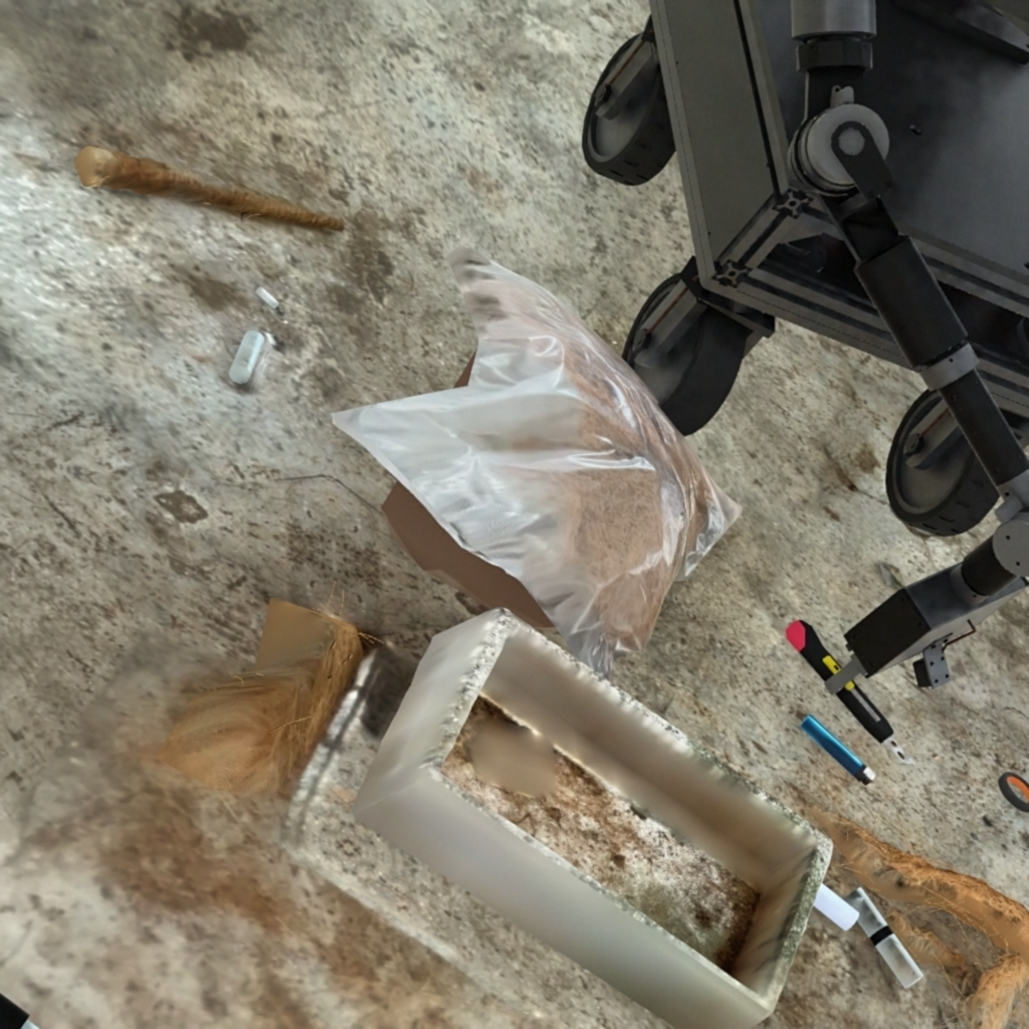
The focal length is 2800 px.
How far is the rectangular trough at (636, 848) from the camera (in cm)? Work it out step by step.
Actual size ≈ 36.5 cm
Endpoints: (404, 696), (795, 953)
Size in pixels = √((795 - 404)² + (953 - 696)²) = 468 px
Depth = focal length · actual size / size in pixels = 2800 · 36.5 / 468 = 218.4 cm
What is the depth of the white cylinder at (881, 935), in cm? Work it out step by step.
Actual size ≈ 9.1 cm
Endpoints: (851, 892), (914, 983)
Size in pixels = √((914 - 851)² + (983 - 892)²) = 111 px
Depth = focal length · actual size / size in pixels = 2800 · 9.1 / 111 = 229.5 cm
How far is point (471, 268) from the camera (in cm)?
252.8
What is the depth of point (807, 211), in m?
2.33
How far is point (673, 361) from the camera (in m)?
2.54
